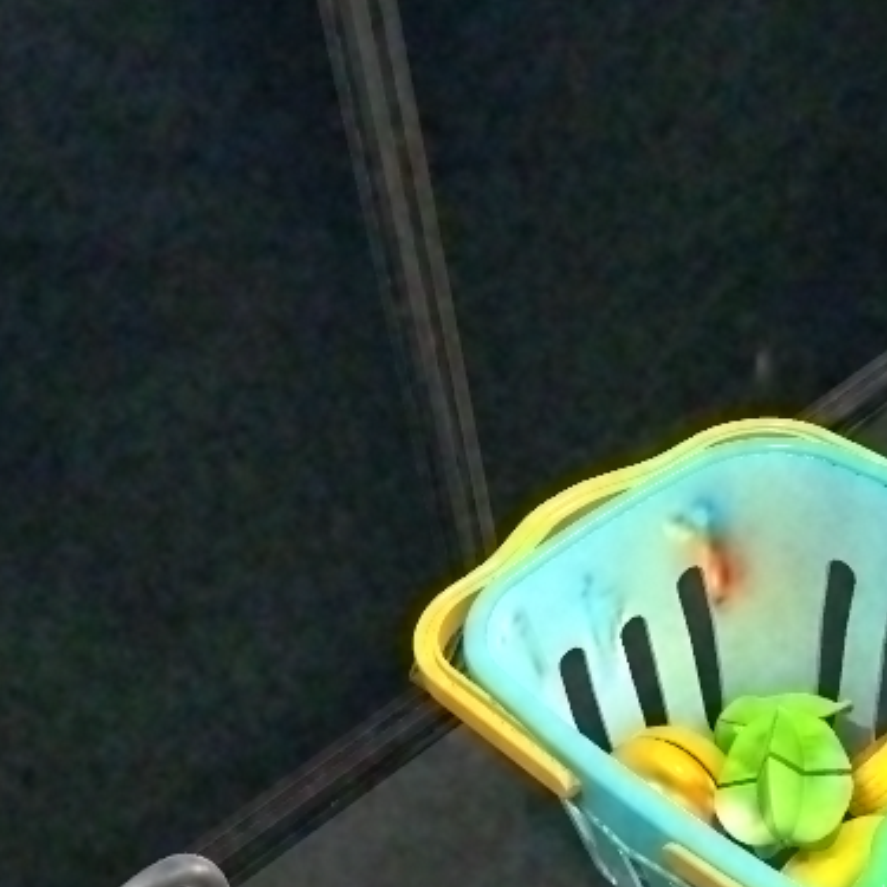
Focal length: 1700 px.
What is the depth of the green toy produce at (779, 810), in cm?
62.8
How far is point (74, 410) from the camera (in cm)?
60.3
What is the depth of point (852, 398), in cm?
86.9
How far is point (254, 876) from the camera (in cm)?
72.9
